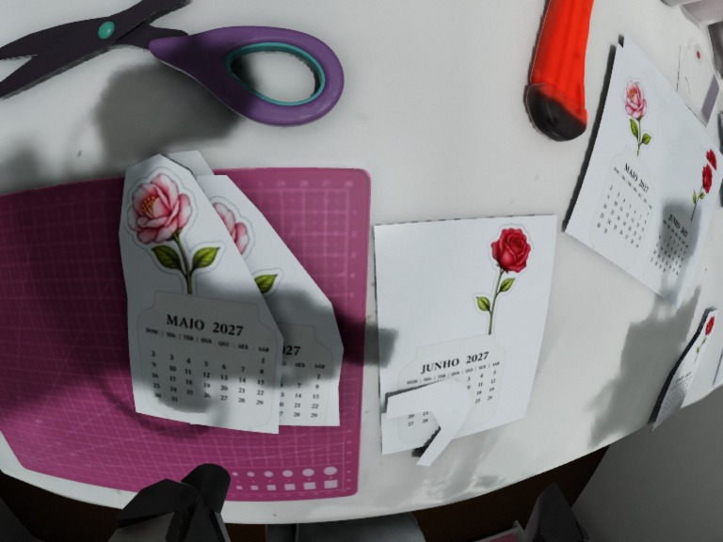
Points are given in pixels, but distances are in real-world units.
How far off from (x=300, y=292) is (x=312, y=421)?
78 millimetres

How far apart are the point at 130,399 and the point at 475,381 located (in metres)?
0.21

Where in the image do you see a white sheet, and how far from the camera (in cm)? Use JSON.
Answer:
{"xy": [659, 167], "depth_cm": 18.5}

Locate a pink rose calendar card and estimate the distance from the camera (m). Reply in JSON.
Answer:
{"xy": [189, 325], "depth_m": 0.146}

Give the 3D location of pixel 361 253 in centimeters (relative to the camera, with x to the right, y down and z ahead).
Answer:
(0.0, -0.8, 16.3)

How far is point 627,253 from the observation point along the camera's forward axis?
0.651ft

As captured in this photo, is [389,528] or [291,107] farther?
[389,528]

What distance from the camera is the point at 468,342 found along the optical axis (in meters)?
0.19

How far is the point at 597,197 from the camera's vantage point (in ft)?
0.58

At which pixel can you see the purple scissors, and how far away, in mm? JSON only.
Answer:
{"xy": [208, 55], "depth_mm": 115}

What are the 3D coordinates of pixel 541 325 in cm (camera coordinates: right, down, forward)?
(11.6, 3.5, 19.8)

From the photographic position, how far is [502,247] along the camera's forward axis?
17.6 cm

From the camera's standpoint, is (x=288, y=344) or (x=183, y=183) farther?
(x=288, y=344)

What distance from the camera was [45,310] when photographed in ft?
0.45

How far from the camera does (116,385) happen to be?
158 millimetres

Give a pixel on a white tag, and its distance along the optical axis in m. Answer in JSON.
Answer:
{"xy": [702, 87], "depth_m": 0.176}

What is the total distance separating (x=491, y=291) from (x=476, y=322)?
0.02 meters

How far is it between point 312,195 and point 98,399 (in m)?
0.18

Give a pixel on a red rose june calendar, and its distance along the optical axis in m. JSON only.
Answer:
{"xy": [451, 328], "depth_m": 0.184}

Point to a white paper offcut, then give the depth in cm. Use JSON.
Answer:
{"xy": [437, 397], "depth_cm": 19.6}

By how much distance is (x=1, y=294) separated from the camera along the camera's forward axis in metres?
0.12

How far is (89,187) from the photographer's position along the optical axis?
0.13 metres
